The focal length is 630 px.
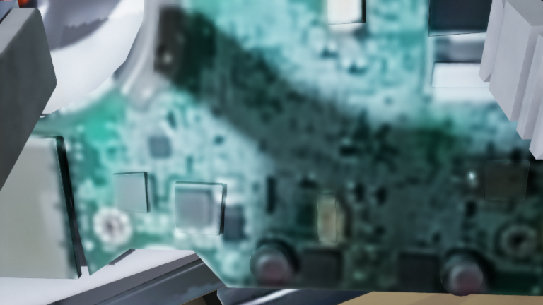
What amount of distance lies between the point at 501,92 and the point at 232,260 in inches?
2.39

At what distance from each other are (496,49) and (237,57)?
45mm

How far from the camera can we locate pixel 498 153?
0.344 feet

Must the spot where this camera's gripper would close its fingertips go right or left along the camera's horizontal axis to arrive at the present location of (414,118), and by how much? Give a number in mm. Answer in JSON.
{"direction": "right", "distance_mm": 24}

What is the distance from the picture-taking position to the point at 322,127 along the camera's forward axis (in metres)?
0.108

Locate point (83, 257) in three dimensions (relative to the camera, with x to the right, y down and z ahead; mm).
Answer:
(-38, 21, 128)

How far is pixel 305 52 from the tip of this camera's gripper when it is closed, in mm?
25

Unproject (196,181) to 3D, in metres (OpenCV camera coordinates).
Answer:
(-0.014, 0.005, 0.114)

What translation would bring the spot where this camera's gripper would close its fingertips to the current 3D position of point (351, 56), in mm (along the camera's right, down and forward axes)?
(13, -1, 23)

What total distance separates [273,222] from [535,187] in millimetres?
45

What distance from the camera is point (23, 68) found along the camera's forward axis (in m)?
0.071

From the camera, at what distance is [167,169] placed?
0.375ft

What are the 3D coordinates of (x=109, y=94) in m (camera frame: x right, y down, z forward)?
(-0.029, -0.010, 0.112)

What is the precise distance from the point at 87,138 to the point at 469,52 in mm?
68

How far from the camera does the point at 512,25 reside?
0.073 metres

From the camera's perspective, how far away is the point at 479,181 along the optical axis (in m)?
0.107

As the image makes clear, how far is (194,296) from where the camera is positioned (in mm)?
179

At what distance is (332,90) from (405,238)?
0.097ft

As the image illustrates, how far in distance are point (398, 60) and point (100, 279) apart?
0.248 feet

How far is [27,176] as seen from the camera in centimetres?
11.6

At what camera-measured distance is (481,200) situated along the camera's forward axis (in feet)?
0.353
